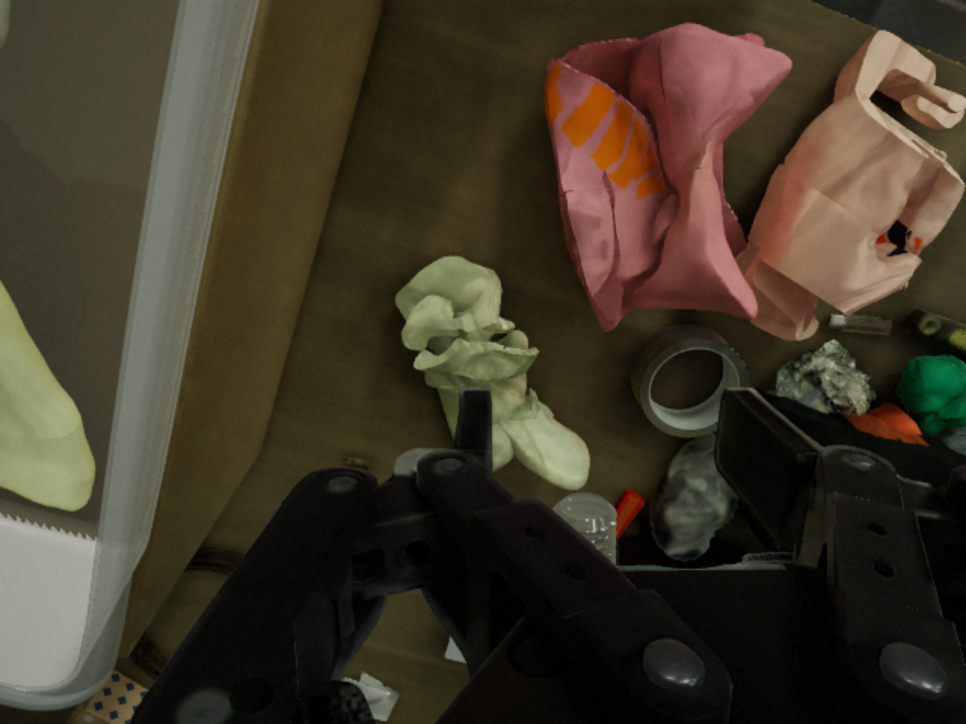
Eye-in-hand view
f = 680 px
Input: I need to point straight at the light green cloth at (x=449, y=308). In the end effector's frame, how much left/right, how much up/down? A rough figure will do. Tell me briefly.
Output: Go 2 inches to the left and 3 inches down.
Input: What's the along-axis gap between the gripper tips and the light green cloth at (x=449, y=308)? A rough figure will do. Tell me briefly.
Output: Around 15 inches to go.
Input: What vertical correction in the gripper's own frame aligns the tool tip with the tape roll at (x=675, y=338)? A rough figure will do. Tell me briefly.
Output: It's 5 inches down in the gripper's frame.
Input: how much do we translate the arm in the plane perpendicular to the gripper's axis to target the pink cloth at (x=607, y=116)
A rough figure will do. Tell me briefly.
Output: You'd go 3 inches to the right and 3 inches up.
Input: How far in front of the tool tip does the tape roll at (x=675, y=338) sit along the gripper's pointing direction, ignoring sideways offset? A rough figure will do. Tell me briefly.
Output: 15 inches more.
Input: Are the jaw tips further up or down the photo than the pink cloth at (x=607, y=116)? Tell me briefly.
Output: In the photo, the jaw tips appear further down.
